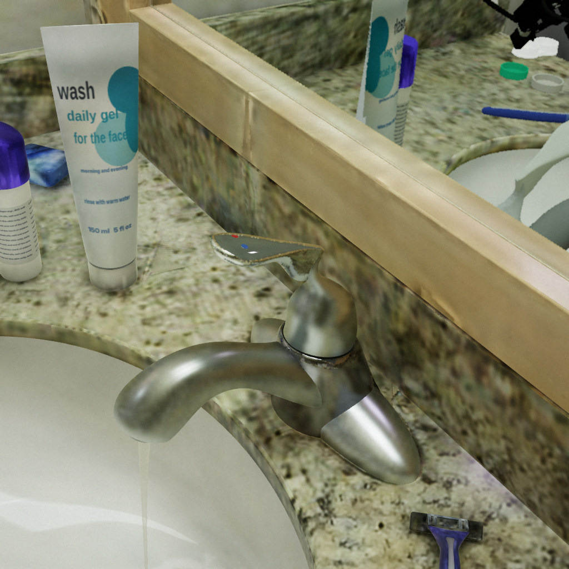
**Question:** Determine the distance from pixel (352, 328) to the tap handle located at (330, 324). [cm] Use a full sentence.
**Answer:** Taking depth into account, pixel (352, 328) and the tap handle located at (330, 324) are 1.8 centimetres apart.

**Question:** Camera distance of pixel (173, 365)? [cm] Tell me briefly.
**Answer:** Pixel (173, 365) is at a depth of 43.8 centimetres.

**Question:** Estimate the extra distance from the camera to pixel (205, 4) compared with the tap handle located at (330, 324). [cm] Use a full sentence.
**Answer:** The distance from the camera to pixel (205, 4) exceeds that to the tap handle located at (330, 324) by 16.7 centimetres.

